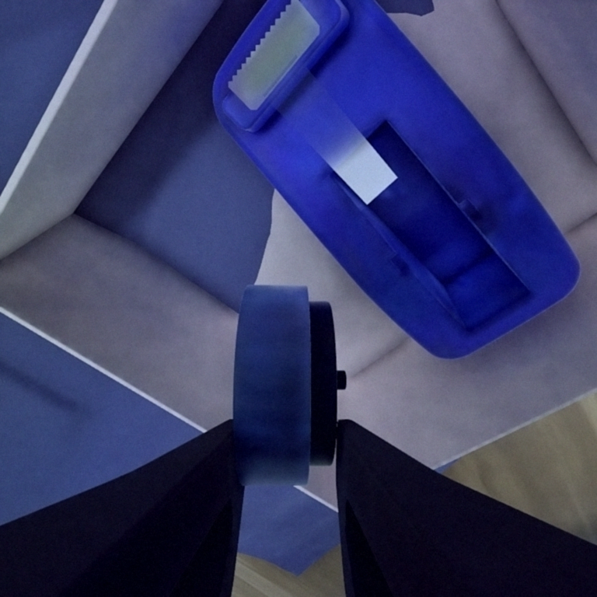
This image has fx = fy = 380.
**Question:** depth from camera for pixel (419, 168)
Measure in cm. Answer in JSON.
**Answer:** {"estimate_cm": 12.1}

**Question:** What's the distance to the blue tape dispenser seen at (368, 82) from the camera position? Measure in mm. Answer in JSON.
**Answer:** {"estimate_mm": 101}

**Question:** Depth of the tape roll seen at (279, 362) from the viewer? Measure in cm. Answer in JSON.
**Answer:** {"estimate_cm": 6.3}

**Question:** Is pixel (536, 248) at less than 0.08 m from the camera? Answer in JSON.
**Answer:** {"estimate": false}

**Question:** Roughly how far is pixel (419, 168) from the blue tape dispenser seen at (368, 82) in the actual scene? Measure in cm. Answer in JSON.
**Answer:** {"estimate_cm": 3.2}

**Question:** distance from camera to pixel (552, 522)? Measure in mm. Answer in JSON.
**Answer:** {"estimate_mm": 276}

